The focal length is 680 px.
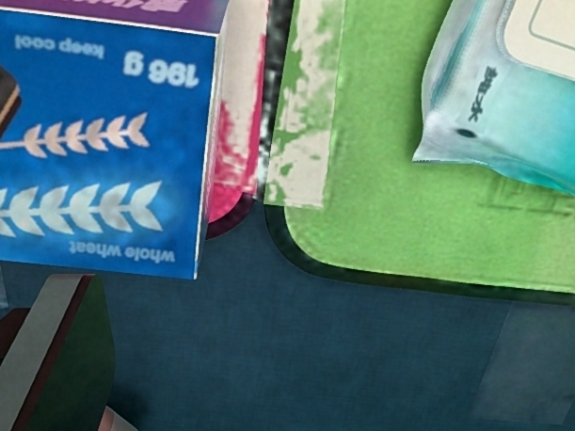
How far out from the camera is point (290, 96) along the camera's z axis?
10.73 inches

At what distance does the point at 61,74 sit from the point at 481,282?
20.8 cm

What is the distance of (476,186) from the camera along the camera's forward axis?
0.29m

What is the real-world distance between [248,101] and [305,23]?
0.04 metres

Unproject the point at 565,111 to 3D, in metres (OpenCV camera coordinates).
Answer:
(0.097, -0.036, 0.237)

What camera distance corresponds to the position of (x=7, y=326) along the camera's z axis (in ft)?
0.32

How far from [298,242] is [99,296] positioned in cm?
20.6

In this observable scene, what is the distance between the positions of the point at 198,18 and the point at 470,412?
260 mm

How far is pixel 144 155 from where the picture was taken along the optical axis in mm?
227

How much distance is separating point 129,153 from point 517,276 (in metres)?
0.19

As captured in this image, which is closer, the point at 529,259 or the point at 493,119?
the point at 493,119

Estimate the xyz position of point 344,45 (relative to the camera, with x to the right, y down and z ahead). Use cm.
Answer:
(2.2, -6.6, 26.3)

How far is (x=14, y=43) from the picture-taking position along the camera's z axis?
20.8 cm

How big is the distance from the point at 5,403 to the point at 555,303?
0.970ft

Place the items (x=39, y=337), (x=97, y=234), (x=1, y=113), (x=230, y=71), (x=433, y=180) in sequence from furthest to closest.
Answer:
(x=433, y=180)
(x=230, y=71)
(x=97, y=234)
(x=1, y=113)
(x=39, y=337)

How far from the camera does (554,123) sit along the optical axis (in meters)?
0.24

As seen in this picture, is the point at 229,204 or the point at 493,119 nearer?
the point at 493,119

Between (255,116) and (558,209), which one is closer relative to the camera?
(255,116)

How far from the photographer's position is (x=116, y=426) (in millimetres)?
333

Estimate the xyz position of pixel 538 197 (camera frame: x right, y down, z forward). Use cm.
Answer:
(11.0, -0.8, 29.6)

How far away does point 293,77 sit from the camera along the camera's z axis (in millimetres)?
269

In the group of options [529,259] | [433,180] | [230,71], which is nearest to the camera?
[230,71]

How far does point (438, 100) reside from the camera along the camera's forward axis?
0.24 m
